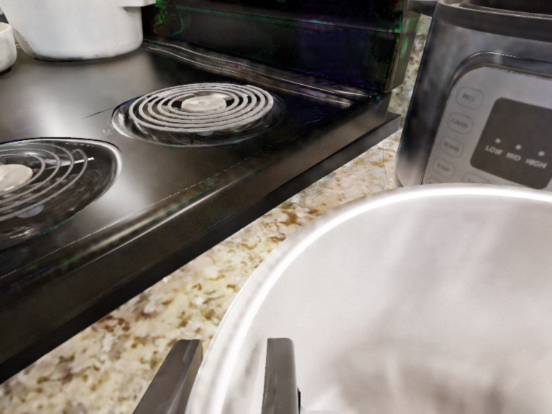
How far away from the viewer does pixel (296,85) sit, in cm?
I'd say 50.1 cm.
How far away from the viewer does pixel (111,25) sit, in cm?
I'd say 58.4 cm.
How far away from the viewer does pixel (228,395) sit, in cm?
I'd say 6.9 cm.
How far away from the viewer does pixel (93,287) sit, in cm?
I'd say 21.9 cm.
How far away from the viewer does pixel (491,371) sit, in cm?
I'd say 18.7 cm.
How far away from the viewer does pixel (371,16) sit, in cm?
I'd say 42.1 cm.
